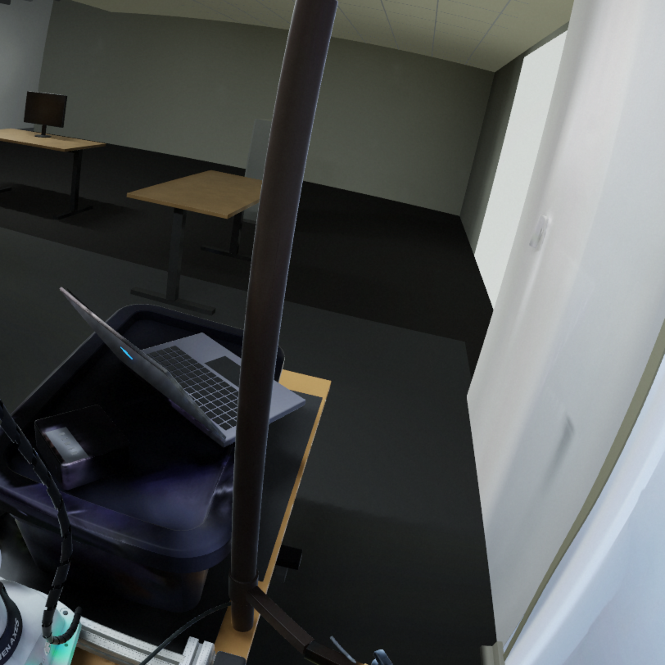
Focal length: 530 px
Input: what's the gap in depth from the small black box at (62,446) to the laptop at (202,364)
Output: 36.8 centimeters
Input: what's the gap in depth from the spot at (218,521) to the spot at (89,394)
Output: 19.3 centimeters
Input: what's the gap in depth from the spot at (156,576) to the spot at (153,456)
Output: 10.9 centimeters
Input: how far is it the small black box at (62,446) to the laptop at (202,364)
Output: 40.1 centimeters
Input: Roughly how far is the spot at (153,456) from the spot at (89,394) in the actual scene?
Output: 19.1 centimeters
